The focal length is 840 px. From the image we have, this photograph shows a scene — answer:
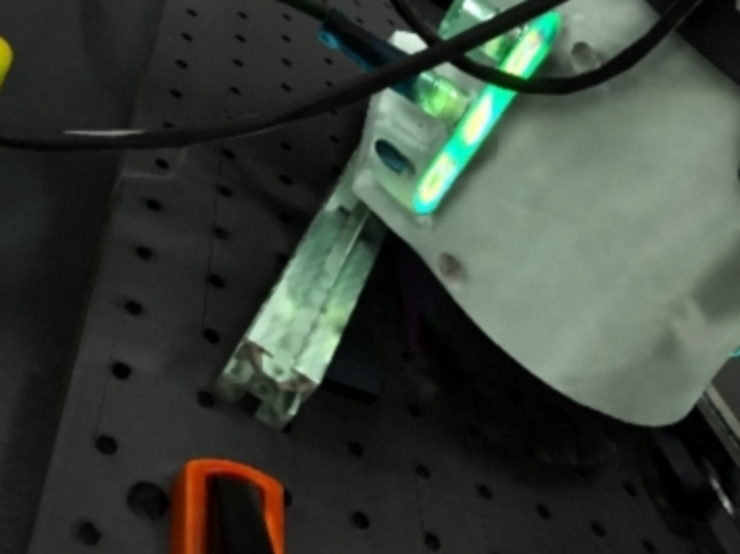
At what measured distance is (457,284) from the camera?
0.284 meters

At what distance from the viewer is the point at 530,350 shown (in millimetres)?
276

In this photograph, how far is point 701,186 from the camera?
0.248m

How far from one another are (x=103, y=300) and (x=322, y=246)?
2.94 inches

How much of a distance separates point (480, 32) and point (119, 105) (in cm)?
17.7

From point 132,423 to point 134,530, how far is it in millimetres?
31

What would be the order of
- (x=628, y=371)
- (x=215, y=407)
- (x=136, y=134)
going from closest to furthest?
(x=136, y=134) → (x=215, y=407) → (x=628, y=371)

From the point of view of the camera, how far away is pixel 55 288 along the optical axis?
0.254 meters

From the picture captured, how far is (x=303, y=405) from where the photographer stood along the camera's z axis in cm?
26.2

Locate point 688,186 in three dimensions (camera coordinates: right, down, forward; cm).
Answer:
(9.3, -2.6, 24.9)

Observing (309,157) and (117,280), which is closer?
(117,280)

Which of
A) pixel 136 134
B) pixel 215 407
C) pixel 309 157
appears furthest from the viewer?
pixel 309 157

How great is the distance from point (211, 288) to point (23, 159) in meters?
0.080

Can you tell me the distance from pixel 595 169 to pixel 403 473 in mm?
112

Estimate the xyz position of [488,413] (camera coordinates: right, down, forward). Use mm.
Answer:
(44, 51, 313)

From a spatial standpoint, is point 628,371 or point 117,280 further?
point 628,371

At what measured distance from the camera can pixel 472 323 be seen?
0.304m

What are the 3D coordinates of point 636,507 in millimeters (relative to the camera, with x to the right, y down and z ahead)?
(103, 89, 325)

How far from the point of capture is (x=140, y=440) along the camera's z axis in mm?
220

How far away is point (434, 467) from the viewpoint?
10.88 inches

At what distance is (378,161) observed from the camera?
30.3 centimetres

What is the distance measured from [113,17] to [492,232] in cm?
21.6
